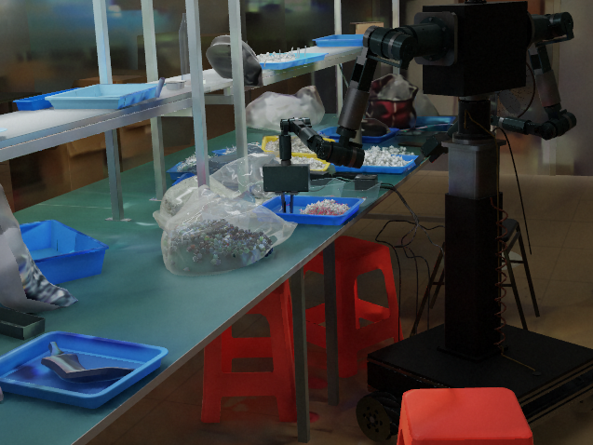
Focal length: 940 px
Operator: So how far is the clear box located at <355, 187> from the light blue container located at <110, 100> (cm)? Answer in JSON.
Robot: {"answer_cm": 110}
Operator: Quick one: depth of the light blue container located at <110, 100> (cm)? Answer in JSON.
Robot: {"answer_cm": 256}
Operator: Which sits in front relative to the camera, the clear box located at <355, 187> or the shelf post located at <195, 76>? Answer in JSON.
Robot: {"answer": "shelf post"}
Operator: the depth at point <436, 81> (cm)? Answer in JSON.
Robot: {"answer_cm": 284}
Operator: Estimate the distance between the camera and point <487, 300>. I need it in cm. Answer in JSON.
Robot: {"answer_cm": 304}
Operator: the depth at point <306, 129> (cm)? Answer in JSON.
Robot: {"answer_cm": 288}
Operator: Say how far the shelf post located at <195, 76> is from point <449, 222>. I need it in cm. Answer in JSON.
Robot: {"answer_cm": 93}
